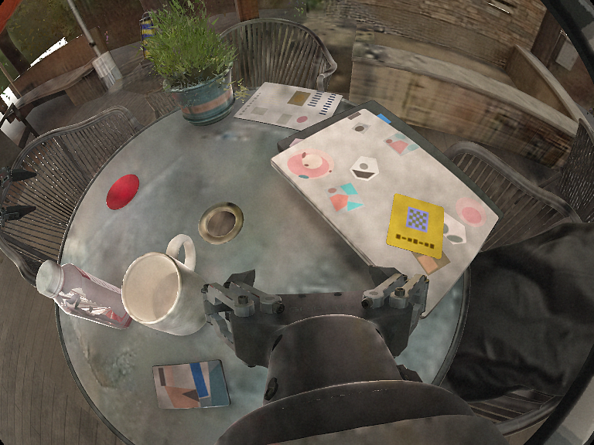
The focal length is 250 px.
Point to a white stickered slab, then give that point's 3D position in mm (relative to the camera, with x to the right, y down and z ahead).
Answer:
[364,150], at (107, -114, 379)

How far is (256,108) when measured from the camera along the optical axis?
525 millimetres

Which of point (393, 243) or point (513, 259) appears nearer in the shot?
point (393, 243)

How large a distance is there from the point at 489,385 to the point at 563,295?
0.651 feet

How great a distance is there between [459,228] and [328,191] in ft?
0.64

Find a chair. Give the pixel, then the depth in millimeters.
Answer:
(462, 147), 501 millimeters

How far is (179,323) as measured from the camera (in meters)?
0.25

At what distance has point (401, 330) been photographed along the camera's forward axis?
10.5 centimetres

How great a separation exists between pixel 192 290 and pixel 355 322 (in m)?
0.23

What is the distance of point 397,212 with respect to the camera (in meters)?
0.32

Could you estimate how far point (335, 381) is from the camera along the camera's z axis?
0.176ft

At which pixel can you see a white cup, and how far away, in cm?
(172,286), 33.1 cm

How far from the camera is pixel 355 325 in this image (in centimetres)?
8.3

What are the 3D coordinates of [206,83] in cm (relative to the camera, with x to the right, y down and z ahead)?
(-17.1, -26.2, 40.6)

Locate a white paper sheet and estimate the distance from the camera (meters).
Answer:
(268, 109), 0.520 meters

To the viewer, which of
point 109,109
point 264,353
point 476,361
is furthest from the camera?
point 109,109

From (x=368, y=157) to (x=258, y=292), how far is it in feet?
1.01

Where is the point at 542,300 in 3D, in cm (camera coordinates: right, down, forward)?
(40.9, 12.9, 26.6)

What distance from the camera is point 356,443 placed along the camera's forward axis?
0.03m

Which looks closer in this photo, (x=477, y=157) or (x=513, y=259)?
(x=513, y=259)

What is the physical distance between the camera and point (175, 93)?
417 mm
